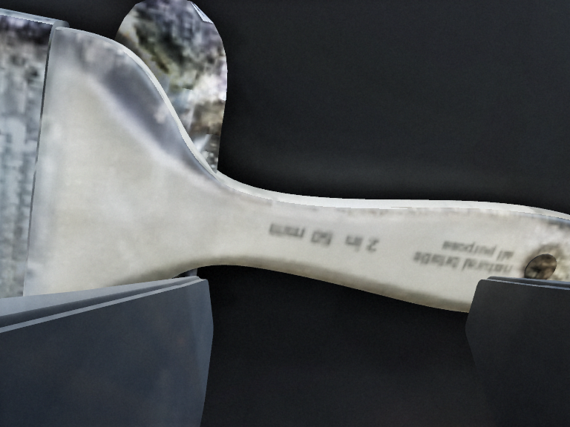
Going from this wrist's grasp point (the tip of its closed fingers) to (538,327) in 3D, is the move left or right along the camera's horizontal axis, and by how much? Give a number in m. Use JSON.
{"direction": "right", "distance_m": 0.020}

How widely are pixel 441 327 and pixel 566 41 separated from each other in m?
0.064

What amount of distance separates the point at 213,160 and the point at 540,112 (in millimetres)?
64

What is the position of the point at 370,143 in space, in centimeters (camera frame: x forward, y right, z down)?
(10.8, 1.6, -1.3)

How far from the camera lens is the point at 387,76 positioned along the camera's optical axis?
104 millimetres

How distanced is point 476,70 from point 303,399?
0.081 m

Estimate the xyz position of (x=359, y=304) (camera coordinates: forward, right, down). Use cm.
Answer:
(12.3, 1.6, 2.0)

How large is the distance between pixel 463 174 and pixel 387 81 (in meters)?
0.025

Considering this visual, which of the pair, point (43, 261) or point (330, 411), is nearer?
point (43, 261)

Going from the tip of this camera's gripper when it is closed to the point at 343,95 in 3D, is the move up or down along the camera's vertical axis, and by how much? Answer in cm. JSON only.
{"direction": "up", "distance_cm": 3.5}

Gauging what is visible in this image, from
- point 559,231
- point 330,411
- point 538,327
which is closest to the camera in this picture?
point 538,327

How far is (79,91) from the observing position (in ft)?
0.283

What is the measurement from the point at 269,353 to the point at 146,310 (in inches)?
3.09

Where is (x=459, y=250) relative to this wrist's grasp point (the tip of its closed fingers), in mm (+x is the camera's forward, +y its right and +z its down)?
(22, 25, -7)

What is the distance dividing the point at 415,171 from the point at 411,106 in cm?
1.3

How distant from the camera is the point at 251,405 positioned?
0.428 feet

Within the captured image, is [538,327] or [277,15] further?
[277,15]

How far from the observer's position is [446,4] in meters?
0.100

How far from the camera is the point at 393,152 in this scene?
0.110 meters

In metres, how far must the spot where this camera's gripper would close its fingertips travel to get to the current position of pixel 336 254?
0.019

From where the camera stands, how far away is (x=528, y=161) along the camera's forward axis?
0.115 meters

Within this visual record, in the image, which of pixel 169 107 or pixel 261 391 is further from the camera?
pixel 261 391

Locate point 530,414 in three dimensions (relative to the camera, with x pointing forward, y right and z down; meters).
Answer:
(0.068, 0.029, 0.024)

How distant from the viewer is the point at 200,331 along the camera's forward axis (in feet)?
0.253

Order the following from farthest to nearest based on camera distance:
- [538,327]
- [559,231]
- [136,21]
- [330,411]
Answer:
[330,411], [559,231], [136,21], [538,327]

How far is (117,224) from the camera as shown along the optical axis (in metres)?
0.096

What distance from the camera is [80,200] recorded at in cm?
9.3
